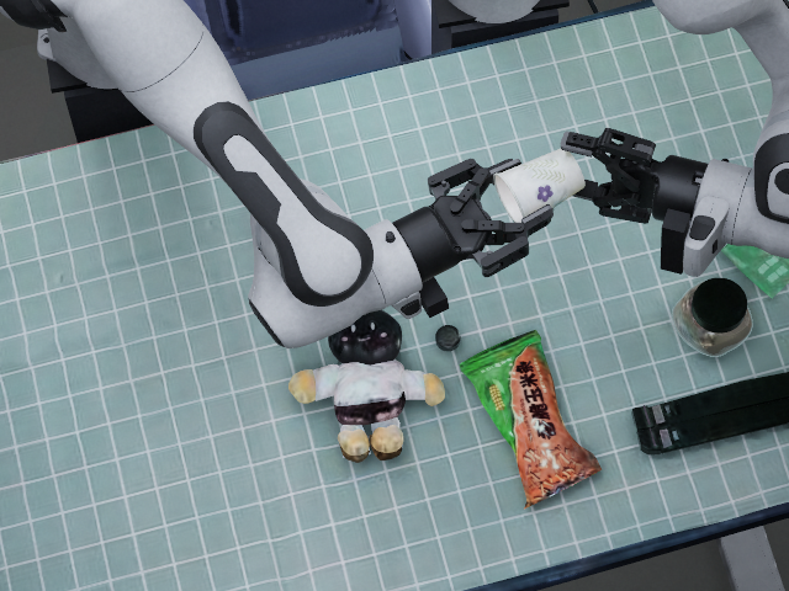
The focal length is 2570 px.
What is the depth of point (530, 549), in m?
3.024
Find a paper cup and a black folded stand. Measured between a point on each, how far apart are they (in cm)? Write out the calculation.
Paper cup: at (522, 193), depth ≈ 284.4 cm
Black folded stand: at (735, 414), depth ≈ 307.0 cm
Gap in the image plane ≈ 36.8 cm
Depth gap = 307.0 - 284.4 = 22.6 cm
Straight-line distance = √(gap in the image plane² + depth gap²) = √(36.8² + 22.6²) = 43.2 cm
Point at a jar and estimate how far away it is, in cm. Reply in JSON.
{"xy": [713, 347], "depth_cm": 306.4}
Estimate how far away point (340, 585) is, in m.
3.010
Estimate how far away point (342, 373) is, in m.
3.066
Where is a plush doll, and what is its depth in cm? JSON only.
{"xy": [374, 385], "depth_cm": 304.9}
